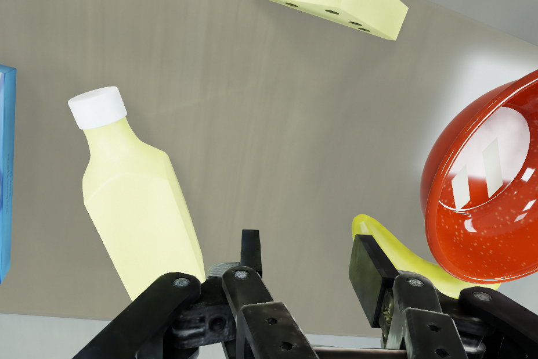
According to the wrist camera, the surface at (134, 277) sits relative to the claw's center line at 0.04 metres down.
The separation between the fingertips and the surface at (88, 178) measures 0.12 metres.
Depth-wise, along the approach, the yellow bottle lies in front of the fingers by 0.05 metres.
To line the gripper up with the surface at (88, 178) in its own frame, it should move 0.11 metres left and 0.02 metres up.
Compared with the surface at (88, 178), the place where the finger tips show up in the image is lower.
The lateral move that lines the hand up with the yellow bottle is 0.09 metres left.
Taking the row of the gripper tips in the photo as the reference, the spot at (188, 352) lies below it.
